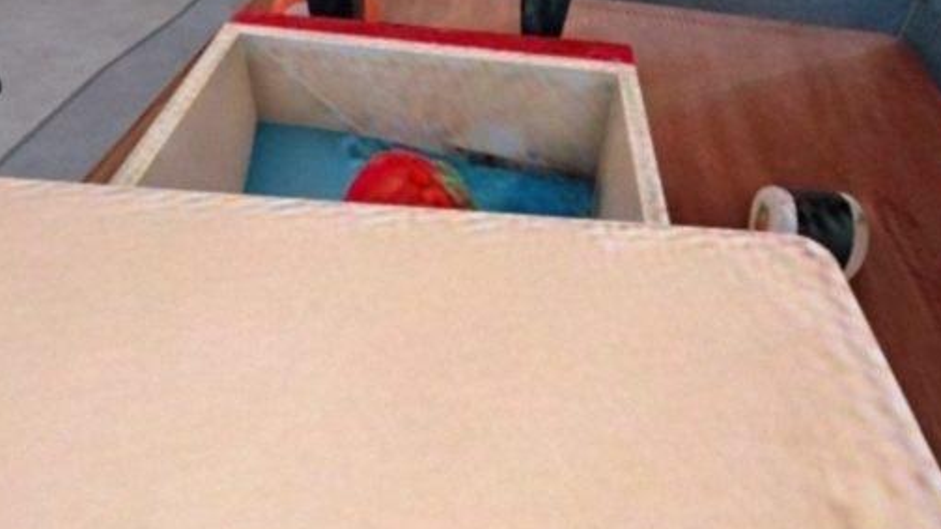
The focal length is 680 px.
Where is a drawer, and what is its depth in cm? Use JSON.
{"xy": [473, 116], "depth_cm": 20.3}
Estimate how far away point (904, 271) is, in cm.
27.3
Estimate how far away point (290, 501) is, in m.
0.07
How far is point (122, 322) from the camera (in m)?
0.09
